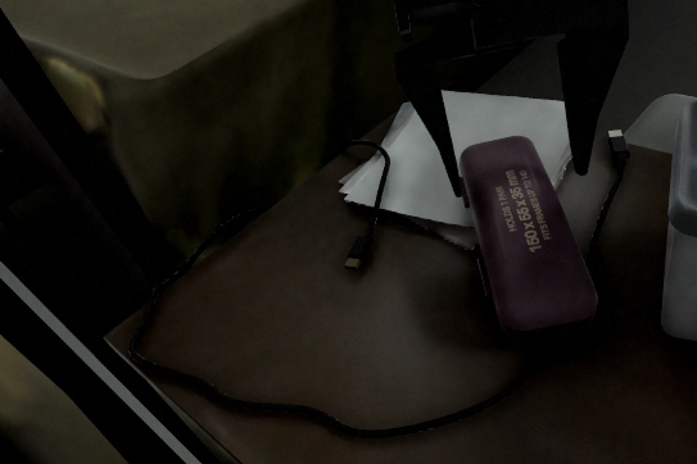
How far into the scene is the purple glasses case, counting from the camera?
Options: 51 cm | 27 cm
Answer: 27 cm
What distance separates the white paper at <402, 117> from the camera?
Options: 91 cm | 46 cm
Answer: 46 cm
Would the purple glasses case make it through a 8.1 cm-wide passage?
Options: No | Yes
Answer: Yes
